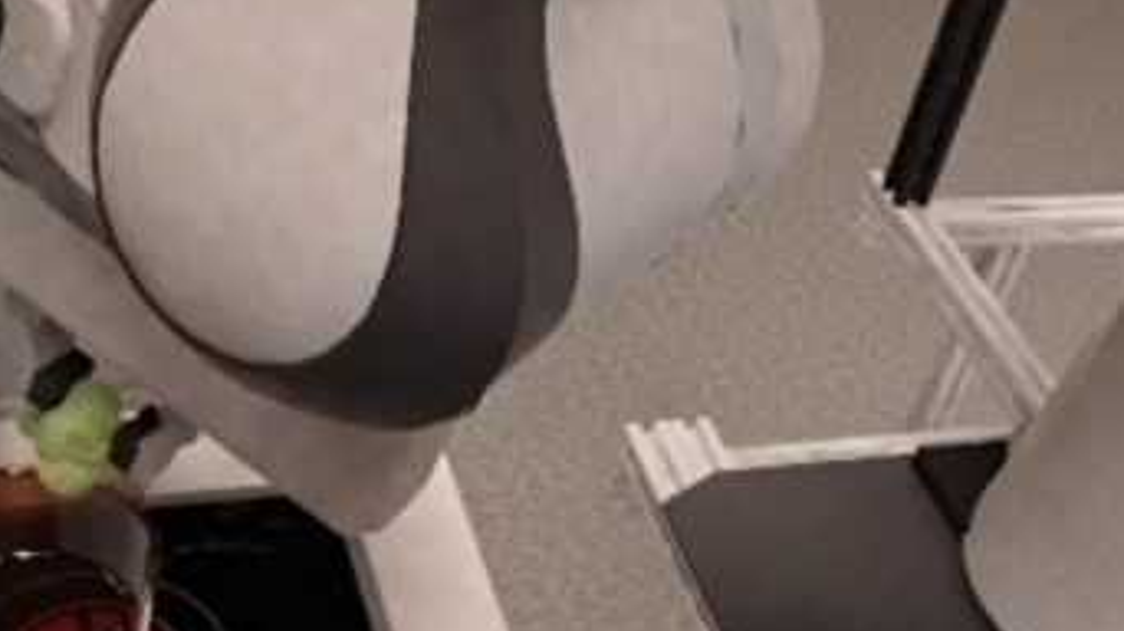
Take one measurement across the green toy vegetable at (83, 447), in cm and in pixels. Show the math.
Physical span ≈ 2.8 cm
Edge pixels: (63, 400), (99, 482)
Span in the image = √((99 − 63)² + (482 − 400)²) = 90 px
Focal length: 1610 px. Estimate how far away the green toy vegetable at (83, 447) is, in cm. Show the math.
Depth = focal length × physical span / span in the image = 1610 × 2.8 / 90 = 50.1 cm
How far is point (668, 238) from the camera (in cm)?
34.6
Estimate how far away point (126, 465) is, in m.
0.51
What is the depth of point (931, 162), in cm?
85.6
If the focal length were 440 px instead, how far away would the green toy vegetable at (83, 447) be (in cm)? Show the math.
Depth = focal length × physical span / span in the image = 440 × 2.8 / 90 = 13.7 cm
